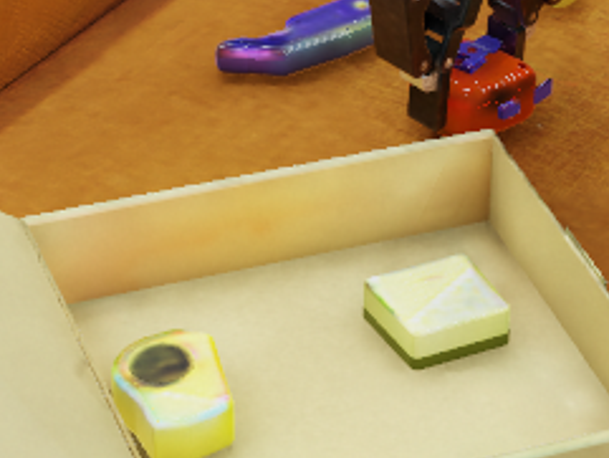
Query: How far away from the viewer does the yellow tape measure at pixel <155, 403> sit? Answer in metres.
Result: 1.42m
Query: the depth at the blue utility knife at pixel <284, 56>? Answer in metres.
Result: 1.70m
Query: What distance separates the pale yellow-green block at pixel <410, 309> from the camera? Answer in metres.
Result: 1.49m
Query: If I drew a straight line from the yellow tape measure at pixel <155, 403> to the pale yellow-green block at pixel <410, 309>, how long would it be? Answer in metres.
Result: 0.14m
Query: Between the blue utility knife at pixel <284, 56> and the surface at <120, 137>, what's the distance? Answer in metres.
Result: 0.10m
